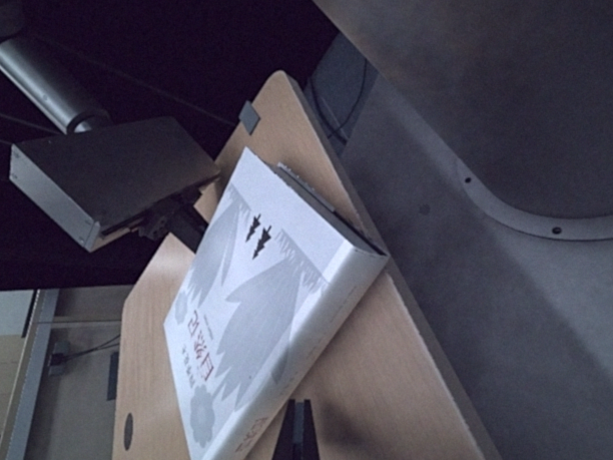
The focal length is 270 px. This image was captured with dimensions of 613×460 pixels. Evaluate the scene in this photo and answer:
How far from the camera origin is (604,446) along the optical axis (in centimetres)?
19.6

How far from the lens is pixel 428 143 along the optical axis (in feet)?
1.114

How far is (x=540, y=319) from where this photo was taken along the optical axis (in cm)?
23.4

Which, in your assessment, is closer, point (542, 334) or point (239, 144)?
point (542, 334)

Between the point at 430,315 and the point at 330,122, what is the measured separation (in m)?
0.978

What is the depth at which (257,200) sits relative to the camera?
200mm

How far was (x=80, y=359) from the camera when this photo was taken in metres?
1.298

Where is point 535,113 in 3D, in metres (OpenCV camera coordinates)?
(0.086, -0.044, 0.101)

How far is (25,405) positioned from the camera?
108.4cm

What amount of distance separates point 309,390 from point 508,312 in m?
0.200

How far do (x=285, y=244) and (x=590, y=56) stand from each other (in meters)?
0.143

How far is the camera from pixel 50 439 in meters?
1.097

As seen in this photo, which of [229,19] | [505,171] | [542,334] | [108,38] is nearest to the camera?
[505,171]

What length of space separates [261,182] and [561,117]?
16.3 cm

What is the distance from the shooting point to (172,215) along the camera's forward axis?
27.0 centimetres

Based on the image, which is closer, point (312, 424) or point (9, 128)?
point (312, 424)

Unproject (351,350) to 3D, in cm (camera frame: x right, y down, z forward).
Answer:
(2.7, 7.4, 16.6)

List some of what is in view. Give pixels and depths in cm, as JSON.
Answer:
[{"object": "white hardcover book", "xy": [264, 299], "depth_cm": 17.4}]
